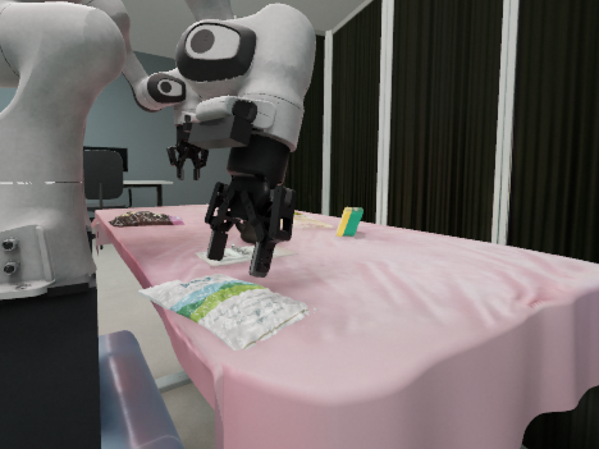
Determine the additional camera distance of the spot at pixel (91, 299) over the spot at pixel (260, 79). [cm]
Roughly 8.2 centimeters.
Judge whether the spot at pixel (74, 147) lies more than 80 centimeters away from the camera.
No.
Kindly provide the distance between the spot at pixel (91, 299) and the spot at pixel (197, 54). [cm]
Roughly 36.6 centimeters.
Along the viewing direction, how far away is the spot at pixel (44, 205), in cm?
Roughly 43.1 centimeters.
